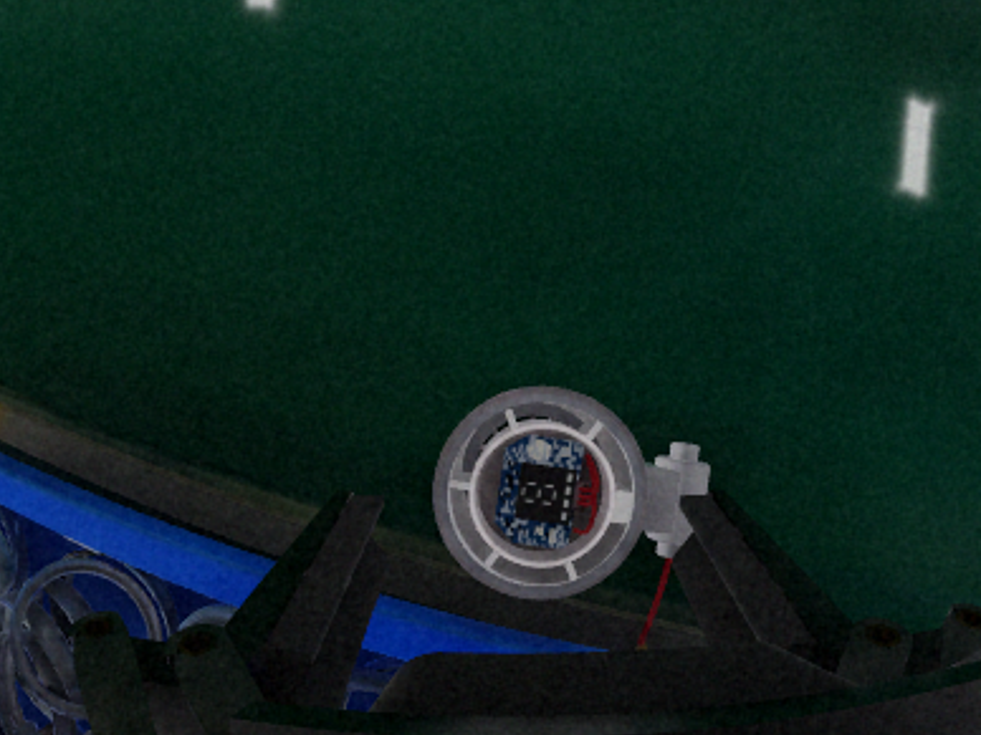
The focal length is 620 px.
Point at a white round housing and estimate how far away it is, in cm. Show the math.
Pixel: (565, 486)
Endpoints: (475, 560), (606, 429)
Span in the image = √((606 − 475)² + (560 − 429)²) = 185 px
Actual span ≈ 5.4 cm
Distance from the camera = focal length × actual span ÷ span in the image = 620 × 5.4 ÷ 185 = 18.1 cm
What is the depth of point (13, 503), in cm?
16.6
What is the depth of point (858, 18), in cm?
21.0
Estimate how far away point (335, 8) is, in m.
0.211
